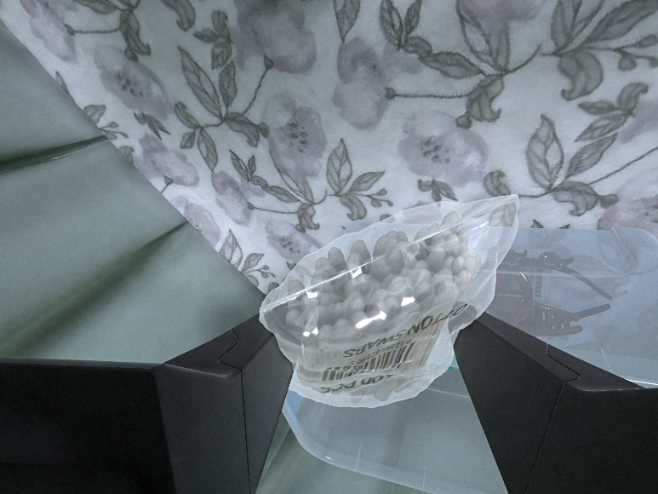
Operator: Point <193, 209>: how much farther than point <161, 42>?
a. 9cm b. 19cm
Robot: a. 9cm
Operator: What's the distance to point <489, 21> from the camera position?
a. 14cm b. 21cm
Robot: b. 21cm
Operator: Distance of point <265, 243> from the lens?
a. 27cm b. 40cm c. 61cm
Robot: b. 40cm
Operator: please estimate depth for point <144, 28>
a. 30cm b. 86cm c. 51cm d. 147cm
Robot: a. 30cm
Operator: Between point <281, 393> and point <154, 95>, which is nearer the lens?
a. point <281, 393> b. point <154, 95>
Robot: a. point <281, 393>
